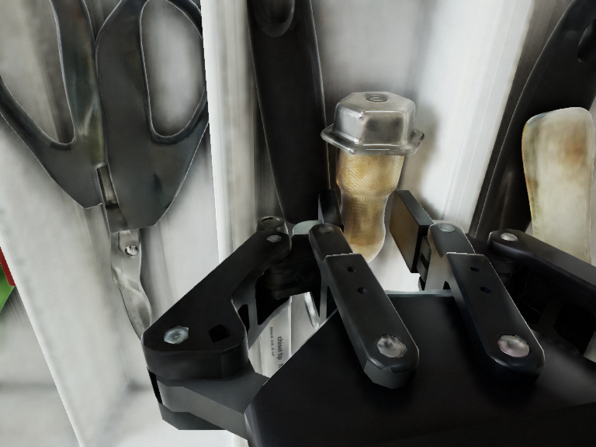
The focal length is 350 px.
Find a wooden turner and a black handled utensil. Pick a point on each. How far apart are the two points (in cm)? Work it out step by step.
Wooden turner: pixel (568, 196), depth ≈ 15.3 cm
Black handled utensil: pixel (282, 117), depth ≈ 15.1 cm
Offset in the image plane ≈ 12.7 cm
Depth offset = 15.3 - 15.1 = 0.2 cm
Straight-line distance = √(offset in the image plane² + depth offset²) = √(12.7² + 0.2²) = 12.7 cm
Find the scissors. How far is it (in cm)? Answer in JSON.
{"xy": [99, 71], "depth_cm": 13.7}
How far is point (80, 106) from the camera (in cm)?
14.1
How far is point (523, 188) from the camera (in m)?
0.172
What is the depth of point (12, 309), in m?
0.220
